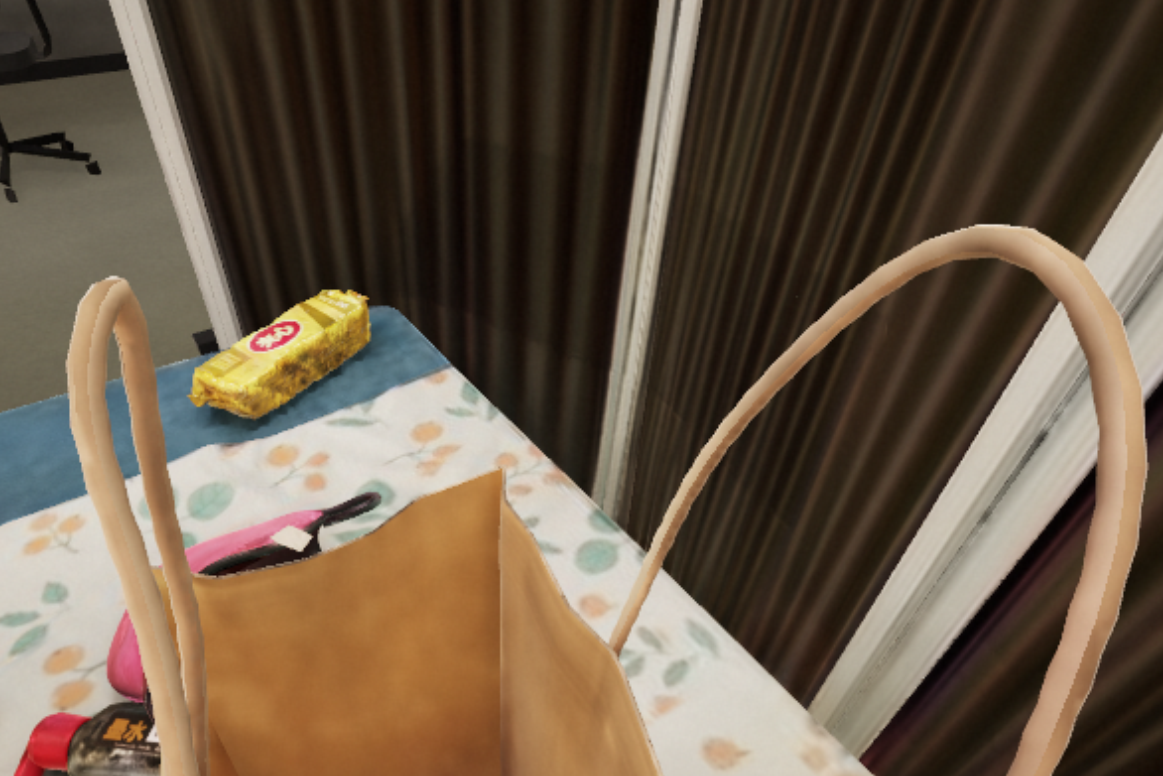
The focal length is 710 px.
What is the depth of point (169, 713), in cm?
8.7
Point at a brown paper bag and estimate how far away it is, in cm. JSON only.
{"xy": [451, 626], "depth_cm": 25.2}
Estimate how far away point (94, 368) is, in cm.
8.0
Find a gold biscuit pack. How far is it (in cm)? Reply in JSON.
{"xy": [258, 368], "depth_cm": 60.6}
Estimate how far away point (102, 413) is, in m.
0.081
